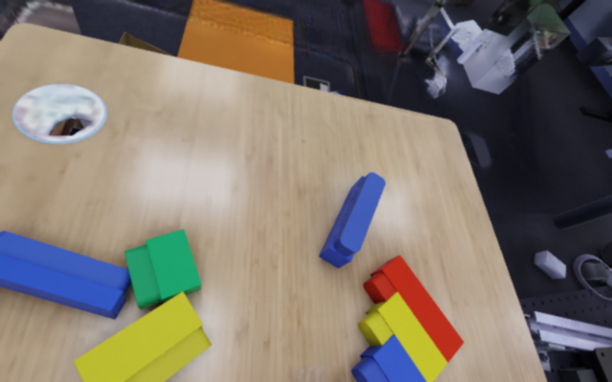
How far does the camera sit from the oval disc at (x=53, y=109) in cm? Round it.
37
What's the 3D distance the red block at (x=376, y=287) to the yellow block at (x=380, y=323) in cm? Round it.
4
What's farther from the viewpoint: the spot at pixel (x=513, y=268) or the green block at (x=173, y=266)?
spot at pixel (x=513, y=268)
Which one's nearer, the spot at pixel (x=17, y=210) or the spot at pixel (x=76, y=114)?
spot at pixel (x=17, y=210)
